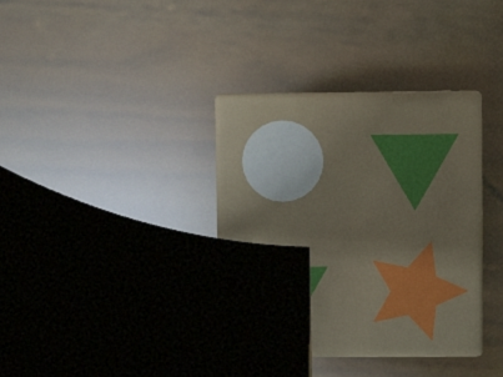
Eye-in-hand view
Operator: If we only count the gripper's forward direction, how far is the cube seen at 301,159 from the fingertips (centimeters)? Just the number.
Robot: 1.4
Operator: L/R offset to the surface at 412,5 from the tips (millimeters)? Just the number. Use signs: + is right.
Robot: 21
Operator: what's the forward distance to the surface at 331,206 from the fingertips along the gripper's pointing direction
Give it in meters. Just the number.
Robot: 0.009
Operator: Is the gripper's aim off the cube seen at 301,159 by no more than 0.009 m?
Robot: Nope
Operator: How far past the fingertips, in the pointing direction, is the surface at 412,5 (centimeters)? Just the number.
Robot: 7.5
